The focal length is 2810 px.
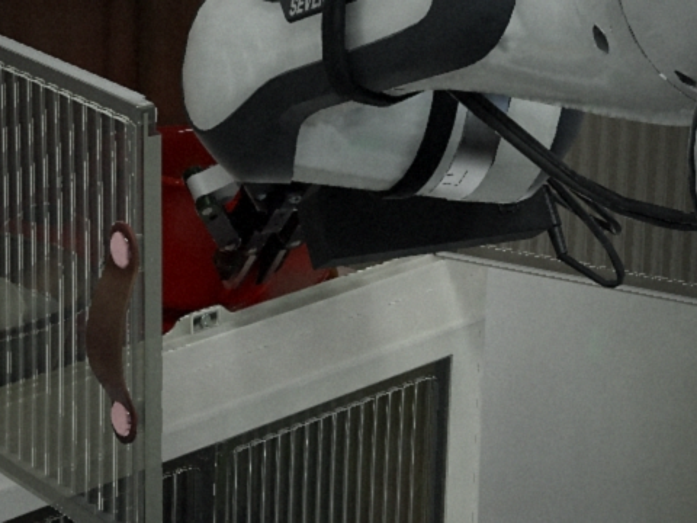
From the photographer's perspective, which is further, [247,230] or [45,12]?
[45,12]

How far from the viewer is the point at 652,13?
40.10 inches

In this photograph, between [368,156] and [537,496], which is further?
[537,496]

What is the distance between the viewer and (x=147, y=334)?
3.828 feet

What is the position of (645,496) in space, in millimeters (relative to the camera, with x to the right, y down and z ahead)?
(249, 197, 2360)

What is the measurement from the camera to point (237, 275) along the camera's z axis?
1.530 m

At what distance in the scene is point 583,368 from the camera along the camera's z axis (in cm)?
225.7

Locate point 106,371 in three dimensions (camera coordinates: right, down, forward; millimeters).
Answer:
(-101, 46, 1170)

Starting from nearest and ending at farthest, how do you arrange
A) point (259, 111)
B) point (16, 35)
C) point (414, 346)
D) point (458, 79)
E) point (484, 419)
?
1. point (458, 79)
2. point (259, 111)
3. point (414, 346)
4. point (16, 35)
5. point (484, 419)

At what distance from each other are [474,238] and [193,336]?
6.79 inches

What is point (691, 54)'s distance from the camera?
1014 mm

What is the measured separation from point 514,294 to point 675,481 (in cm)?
30.7

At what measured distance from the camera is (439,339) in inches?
63.94

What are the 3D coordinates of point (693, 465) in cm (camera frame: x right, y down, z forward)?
(29.5, 17.4, 240.0)

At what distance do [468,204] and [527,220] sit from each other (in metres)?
0.034

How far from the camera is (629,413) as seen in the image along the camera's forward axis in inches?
91.20

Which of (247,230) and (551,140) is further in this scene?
(247,230)

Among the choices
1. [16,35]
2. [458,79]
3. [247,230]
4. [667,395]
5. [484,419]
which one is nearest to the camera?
[458,79]

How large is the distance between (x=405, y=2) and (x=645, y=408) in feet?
4.122

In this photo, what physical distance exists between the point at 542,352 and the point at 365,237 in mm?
868

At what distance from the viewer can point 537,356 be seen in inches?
87.07

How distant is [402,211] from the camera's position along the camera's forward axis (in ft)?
4.516

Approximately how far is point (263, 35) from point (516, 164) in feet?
0.450
